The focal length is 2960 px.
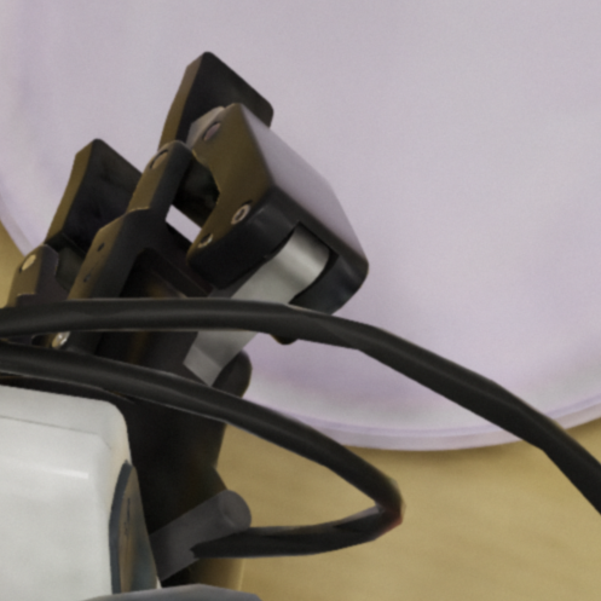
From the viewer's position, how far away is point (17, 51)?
79.4cm

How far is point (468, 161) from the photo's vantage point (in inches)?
30.94

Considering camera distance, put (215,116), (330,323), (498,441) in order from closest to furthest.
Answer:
(330,323) < (215,116) < (498,441)

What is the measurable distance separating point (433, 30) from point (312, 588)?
0.157 m

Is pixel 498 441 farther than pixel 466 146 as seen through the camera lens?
No

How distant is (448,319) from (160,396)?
321 millimetres

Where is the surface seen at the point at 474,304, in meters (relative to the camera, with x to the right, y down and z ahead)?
(0.045, 0.001, 0.773)

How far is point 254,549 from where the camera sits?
1.661 feet

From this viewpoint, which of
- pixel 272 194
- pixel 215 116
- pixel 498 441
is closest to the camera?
pixel 272 194

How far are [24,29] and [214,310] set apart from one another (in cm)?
35.6

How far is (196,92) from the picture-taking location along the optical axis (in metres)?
0.644

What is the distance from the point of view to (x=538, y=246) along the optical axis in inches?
30.65

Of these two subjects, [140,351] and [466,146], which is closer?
[140,351]

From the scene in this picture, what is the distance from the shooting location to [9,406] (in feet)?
1.535

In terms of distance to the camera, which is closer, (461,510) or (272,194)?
(272,194)

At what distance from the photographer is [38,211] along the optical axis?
2.533ft

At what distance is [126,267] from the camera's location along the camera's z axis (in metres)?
0.594

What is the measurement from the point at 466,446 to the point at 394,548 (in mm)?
36

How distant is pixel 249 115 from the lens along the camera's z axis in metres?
0.602

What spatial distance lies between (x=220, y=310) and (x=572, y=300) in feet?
1.084

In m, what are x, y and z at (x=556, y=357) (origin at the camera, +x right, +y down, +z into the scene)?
(0.067, 0.015, 0.769)

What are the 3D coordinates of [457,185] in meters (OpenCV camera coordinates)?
(0.042, -0.030, 0.784)

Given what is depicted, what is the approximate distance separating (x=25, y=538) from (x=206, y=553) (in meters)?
0.055
